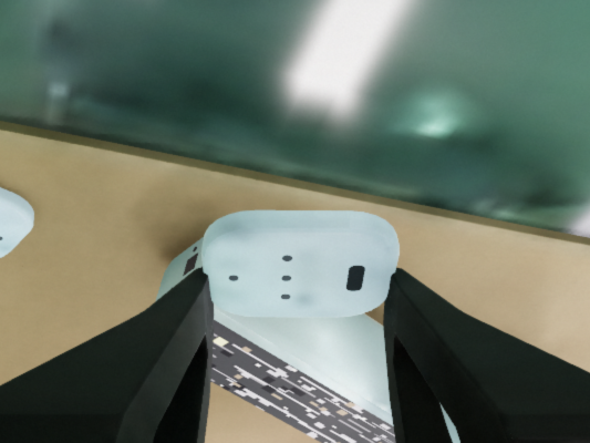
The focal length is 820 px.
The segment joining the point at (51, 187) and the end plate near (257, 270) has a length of 8 cm.
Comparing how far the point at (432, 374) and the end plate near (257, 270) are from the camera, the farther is the end plate near (257, 270).
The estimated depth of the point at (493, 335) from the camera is 12 cm.
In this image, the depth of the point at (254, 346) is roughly 21 cm.
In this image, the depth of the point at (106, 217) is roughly 22 cm.
